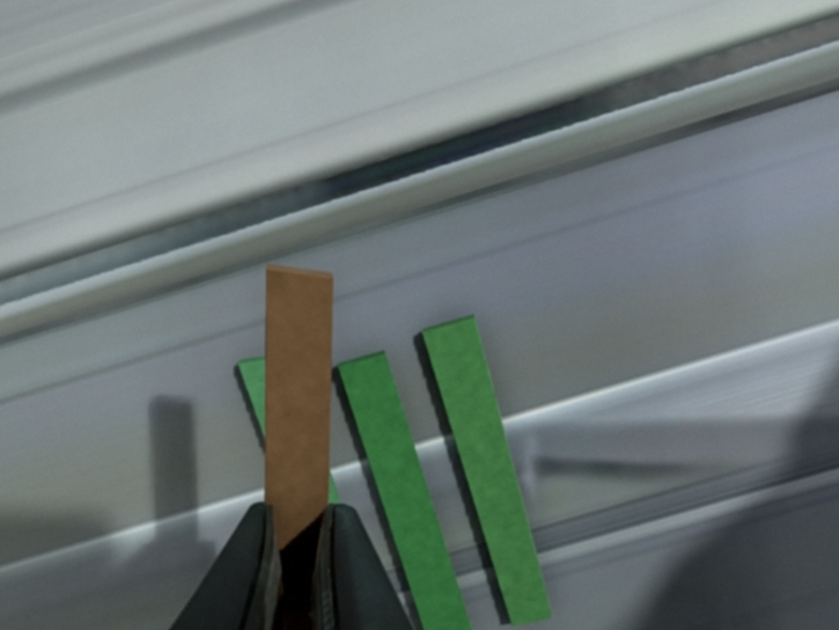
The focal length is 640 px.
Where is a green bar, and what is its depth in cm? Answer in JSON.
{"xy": [382, 396], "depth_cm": 14.2}
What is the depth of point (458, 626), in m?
0.153
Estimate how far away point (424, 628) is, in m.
0.153
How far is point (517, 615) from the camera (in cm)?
15.3
